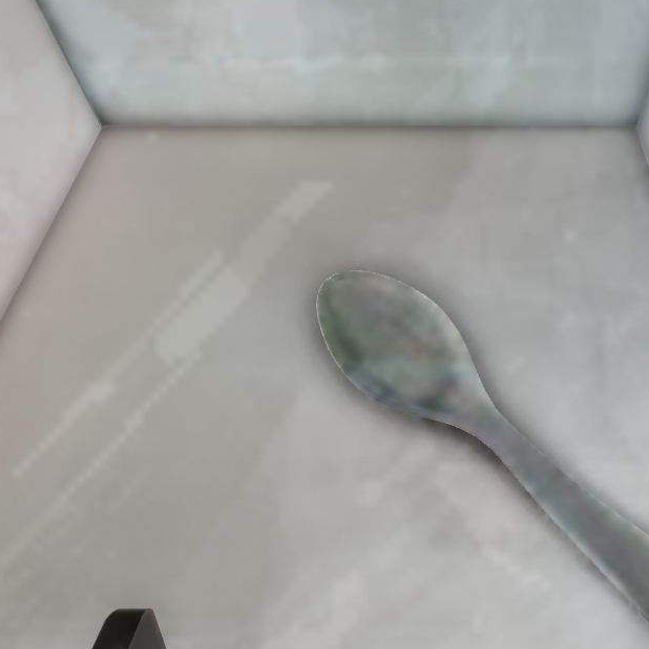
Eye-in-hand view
Q1. From this vantage point, how far off is the grey utensil near (426, 344) in centimetres? Digits only.
A1. 18.7

Q2. From this vantage point, how far off is point (377, 89) in centimetres? Digits only.
A2. 24.7

Q3. From this vantage point, how far off is point (277, 231) in centimetres? Digits only.
A3. 22.9

Q4. From this vantage point, how far off is point (403, 145) in centimetres? Digits only.
A4. 25.1

Q5. From this vantage point, how far off is point (473, 254) in centimetres? Digits only.
A5. 21.1

Q6. From this vantage point, how far off is point (318, 203) in centimetres? Digits only.
A6. 23.5

Q7. Work out how far point (455, 313) is from the camera's viewpoint. In centimetres, please. Digits only.
A7. 19.6

Q8. Calculate the distance from the grey utensil near (426, 344) to point (402, 301). In centimetres, please. Digits only.
A8. 1.8

